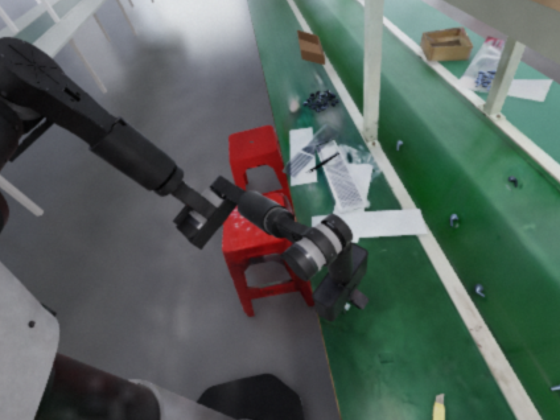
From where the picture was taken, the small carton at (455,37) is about 1393 millimeters away.
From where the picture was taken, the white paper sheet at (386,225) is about 818 millimeters away.
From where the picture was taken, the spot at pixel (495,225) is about 760 millimeters away.
